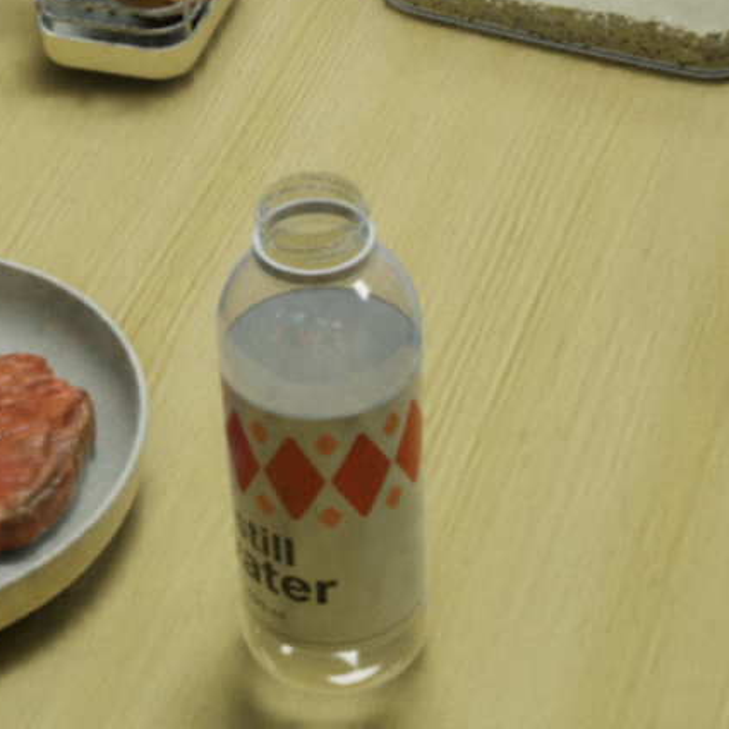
[INFO] 3D distance between the silver wire utensil holder at x=115, y=43 and the clear water bottle at x=292, y=343 (millimetres): 403
[INFO] farther from camera (the silver wire utensil holder at x=115, y=43 vs the clear water bottle at x=292, y=343): silver wire utensil holder
[INFO] width (the clear water bottle at x=292, y=343) (millimetres): 66
